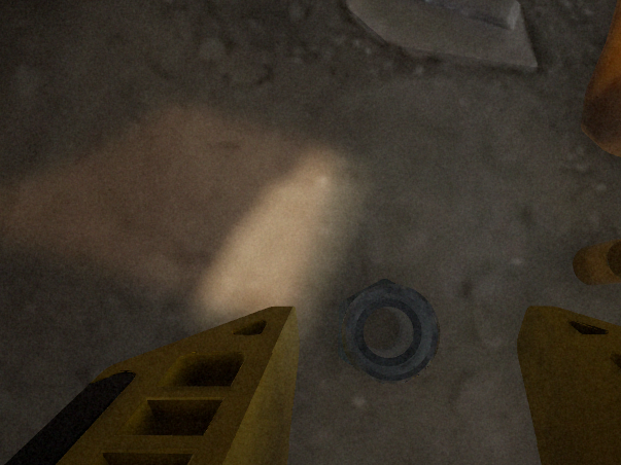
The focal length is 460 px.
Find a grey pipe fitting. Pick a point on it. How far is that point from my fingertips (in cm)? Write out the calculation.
Where the fingertips would meet: pixel (410, 324), depth ≈ 10.2 cm
Grey pipe fitting: pixel (413, 348), depth ≈ 10.6 cm
Forward = object depth - fingertip depth = 10.6 - 10.2 = 0.4 cm
Right of the fingertips ≈ 0.1 cm
Down from the fingertips ≈ 0.6 cm
Total distance = sqrt(forward^2 + right^2 + down^2) = sqrt(0.4^2 + 0.1^2 + 0.6^2) = 0.7 cm
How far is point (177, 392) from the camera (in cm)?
6.7
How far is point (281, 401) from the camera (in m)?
0.087
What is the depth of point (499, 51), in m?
0.142
